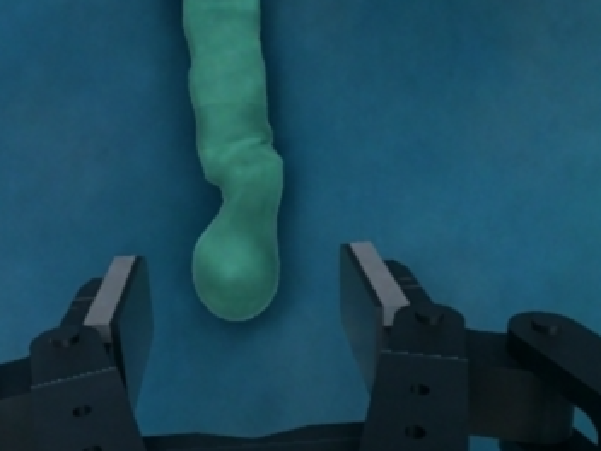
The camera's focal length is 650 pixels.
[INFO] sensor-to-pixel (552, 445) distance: 11cm
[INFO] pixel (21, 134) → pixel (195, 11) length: 7cm
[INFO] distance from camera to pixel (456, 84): 21cm
